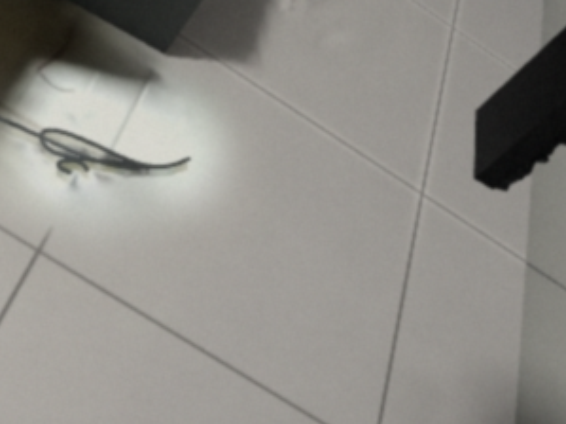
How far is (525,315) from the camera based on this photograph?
1268 mm

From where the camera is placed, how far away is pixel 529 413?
3.842ft

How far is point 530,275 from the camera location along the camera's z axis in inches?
51.97

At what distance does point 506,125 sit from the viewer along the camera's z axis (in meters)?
0.26
